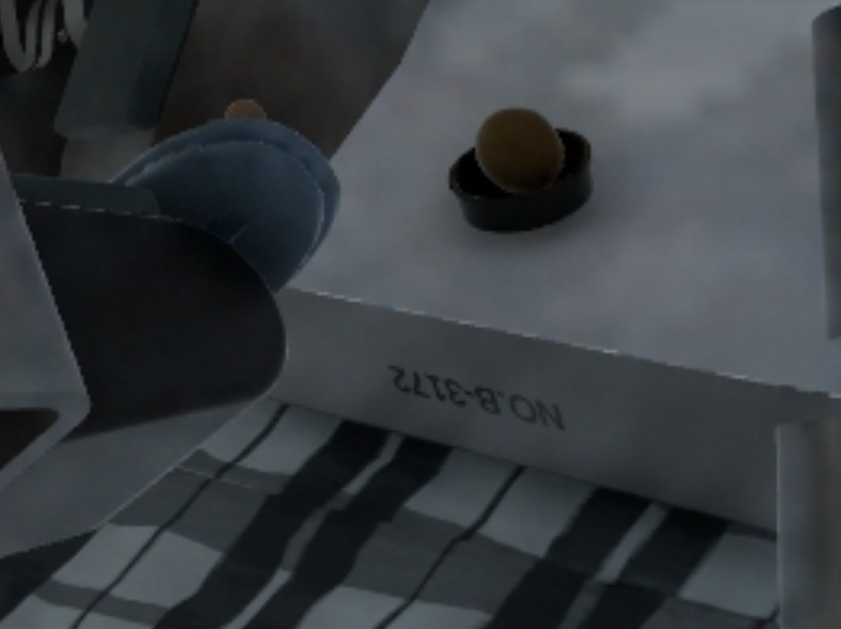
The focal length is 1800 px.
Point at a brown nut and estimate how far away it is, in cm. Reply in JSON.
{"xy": [531, 139], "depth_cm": 40.1}
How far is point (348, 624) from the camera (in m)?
0.317
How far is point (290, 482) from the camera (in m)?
0.354
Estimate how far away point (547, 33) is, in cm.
48.5
